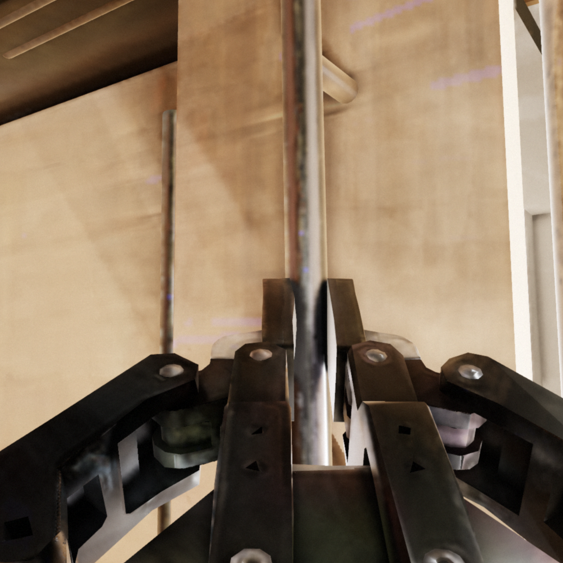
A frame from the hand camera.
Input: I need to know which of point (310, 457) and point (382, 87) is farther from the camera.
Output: Point (382, 87)
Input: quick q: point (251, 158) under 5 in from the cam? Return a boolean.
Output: False
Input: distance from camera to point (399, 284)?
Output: Approx. 7.6 in
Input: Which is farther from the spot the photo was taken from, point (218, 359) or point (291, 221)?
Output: Point (291, 221)
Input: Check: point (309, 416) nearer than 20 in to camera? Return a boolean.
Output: True
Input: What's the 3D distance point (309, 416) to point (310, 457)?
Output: Approx. 0.4 in
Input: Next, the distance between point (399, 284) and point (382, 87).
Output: Approx. 2.5 in
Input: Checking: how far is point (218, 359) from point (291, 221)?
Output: Approx. 2.0 in
